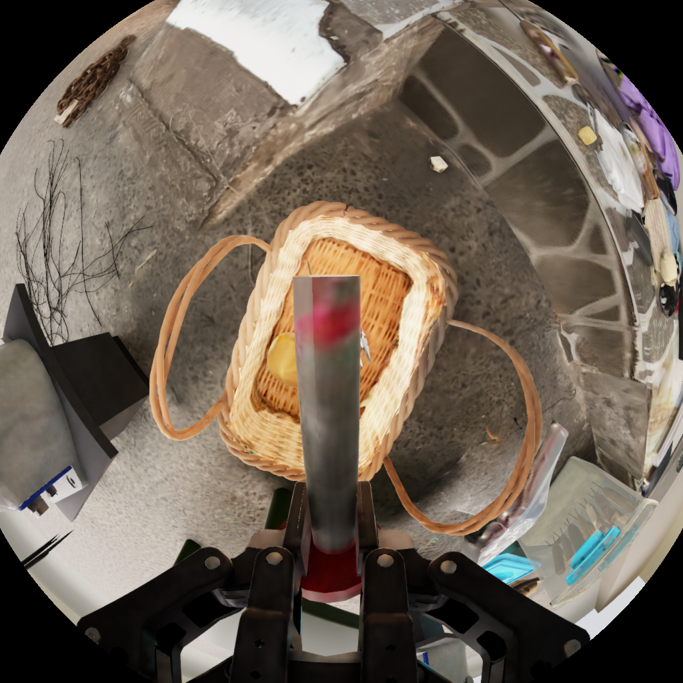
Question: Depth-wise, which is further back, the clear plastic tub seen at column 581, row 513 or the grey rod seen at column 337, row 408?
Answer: The clear plastic tub is deeper.

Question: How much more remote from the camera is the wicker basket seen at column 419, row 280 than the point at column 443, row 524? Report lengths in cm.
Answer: 14.4 centimetres behind.

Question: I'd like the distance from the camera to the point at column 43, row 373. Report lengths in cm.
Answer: Close to 12.3 centimetres.

